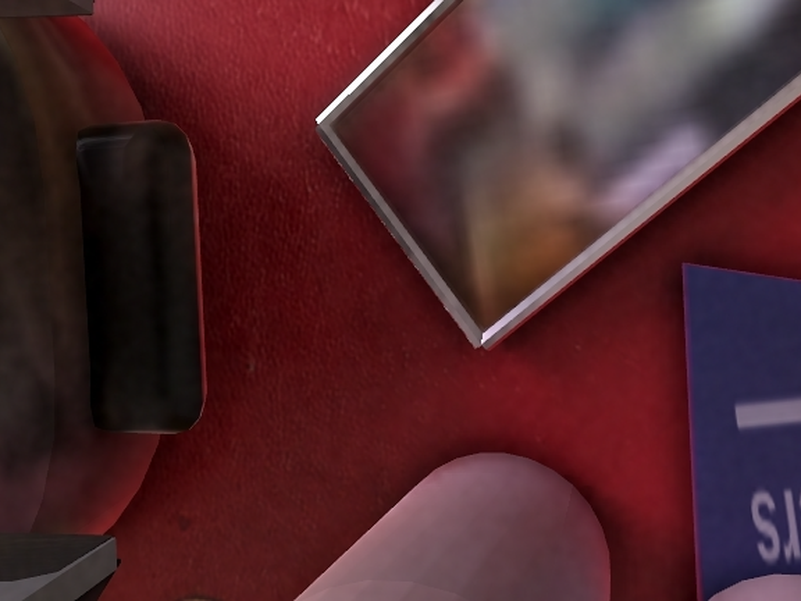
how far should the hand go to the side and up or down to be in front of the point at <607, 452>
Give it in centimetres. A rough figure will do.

11 cm to the right and 5 cm down to line up with the point at <607, 452>.

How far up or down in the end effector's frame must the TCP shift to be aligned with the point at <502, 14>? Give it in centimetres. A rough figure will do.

The TCP, moving up or down in the gripper's frame to center on the point at <502, 14>, needs to go 7 cm up.

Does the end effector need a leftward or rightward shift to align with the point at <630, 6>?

Right, as far as I can tell.

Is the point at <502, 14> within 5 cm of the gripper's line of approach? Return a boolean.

False

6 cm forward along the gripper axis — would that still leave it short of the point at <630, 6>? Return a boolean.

False

